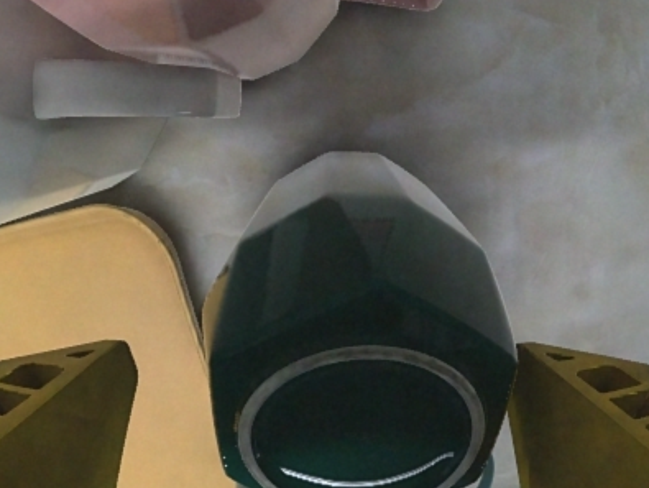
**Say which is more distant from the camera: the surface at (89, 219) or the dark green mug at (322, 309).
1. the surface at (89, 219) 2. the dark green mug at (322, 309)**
1. the surface at (89, 219)

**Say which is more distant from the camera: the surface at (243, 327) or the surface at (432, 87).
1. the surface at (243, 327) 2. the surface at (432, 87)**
2. the surface at (432, 87)

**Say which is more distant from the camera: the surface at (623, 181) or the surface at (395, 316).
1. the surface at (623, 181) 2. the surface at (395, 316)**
1. the surface at (623, 181)

